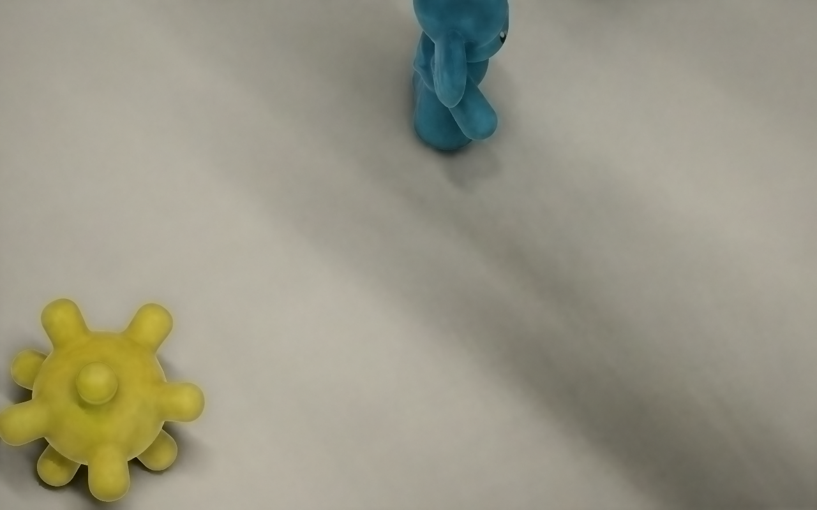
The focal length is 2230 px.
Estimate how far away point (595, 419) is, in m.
0.857
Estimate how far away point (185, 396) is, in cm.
80.0
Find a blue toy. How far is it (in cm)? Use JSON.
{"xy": [456, 108], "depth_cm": 88.0}
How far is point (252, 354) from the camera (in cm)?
86.3
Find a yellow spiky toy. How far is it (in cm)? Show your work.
Position in the image: (87, 395)
Opposite edges: (50, 484), (156, 303)
Apparent size = sqrt((156 - 50)^2 + (484 - 303)^2) = 210 px
True size: about 7.8 cm
Distance = focal length * true size / apparent size = 2230 * 7.8 / 210 = 82.8 cm
